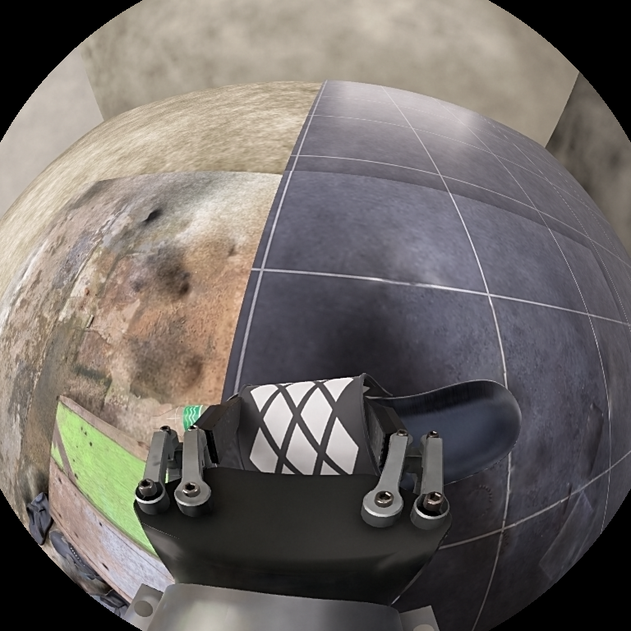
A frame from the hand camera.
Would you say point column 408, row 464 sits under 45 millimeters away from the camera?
No.
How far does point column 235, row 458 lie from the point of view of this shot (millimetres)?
167 millimeters.
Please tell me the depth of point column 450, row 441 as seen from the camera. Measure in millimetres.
169 millimeters.
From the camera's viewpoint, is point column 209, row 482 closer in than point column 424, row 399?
Yes.
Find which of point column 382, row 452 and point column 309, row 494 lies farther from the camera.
Point column 382, row 452.
